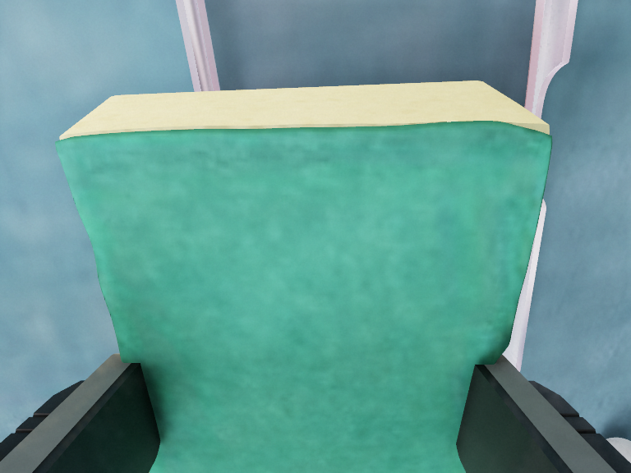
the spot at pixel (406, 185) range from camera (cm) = 6.1
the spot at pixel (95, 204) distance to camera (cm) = 6.2
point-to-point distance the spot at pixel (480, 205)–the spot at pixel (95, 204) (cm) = 5.5
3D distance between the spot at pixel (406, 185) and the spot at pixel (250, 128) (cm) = 2.3
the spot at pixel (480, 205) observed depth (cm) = 6.2
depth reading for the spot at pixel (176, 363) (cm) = 7.7
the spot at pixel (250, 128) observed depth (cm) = 6.0
